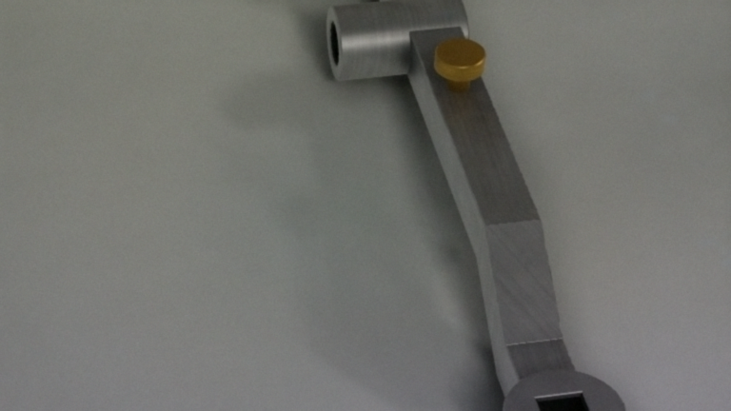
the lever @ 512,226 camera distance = 0.488 m
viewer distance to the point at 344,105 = 0.548 m
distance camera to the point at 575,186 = 0.534 m
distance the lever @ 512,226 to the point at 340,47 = 0.072 m
